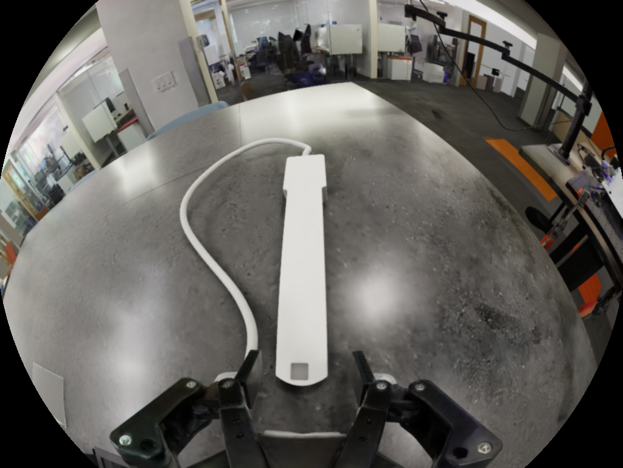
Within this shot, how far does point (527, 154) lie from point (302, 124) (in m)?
0.515

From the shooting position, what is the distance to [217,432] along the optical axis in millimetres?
122

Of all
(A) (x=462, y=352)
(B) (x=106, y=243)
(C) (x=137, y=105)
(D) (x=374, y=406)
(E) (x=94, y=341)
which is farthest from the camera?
(C) (x=137, y=105)

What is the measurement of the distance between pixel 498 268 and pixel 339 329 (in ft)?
0.653

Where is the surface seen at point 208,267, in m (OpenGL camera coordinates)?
(-0.118, -0.038, -0.228)

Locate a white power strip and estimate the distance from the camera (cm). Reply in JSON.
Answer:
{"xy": [305, 298], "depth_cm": 16.9}

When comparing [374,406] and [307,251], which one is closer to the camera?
[374,406]

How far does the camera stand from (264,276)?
216 mm

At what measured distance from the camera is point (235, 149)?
0.380m

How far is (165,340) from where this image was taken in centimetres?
17.6

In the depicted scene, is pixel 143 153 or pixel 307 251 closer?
pixel 307 251

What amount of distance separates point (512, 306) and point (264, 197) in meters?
0.337

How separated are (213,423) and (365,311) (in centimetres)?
17.8

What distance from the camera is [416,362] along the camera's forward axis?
15.0 centimetres

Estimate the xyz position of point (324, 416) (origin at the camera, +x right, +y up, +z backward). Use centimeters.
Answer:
(1.1, -14.7, -13.2)

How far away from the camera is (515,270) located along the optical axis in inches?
7.08

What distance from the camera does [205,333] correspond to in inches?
7.18

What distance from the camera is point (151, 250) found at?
0.252 metres
